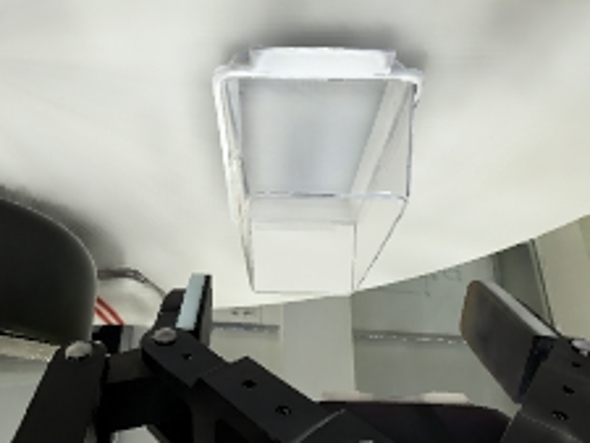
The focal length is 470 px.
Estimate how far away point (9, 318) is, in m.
0.323
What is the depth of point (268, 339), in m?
1.293
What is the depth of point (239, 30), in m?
0.218
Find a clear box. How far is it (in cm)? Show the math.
Location: (339, 171)
Opposite edges: (233, 184), (411, 188)
Size in the image = sqrt((411 - 233)^2 + (188 - 184)^2) = 178 px
Physical size: about 8.3 cm
Depth = focal length * physical size / size in the image = 470 * 8.3 / 178 = 21.9 cm
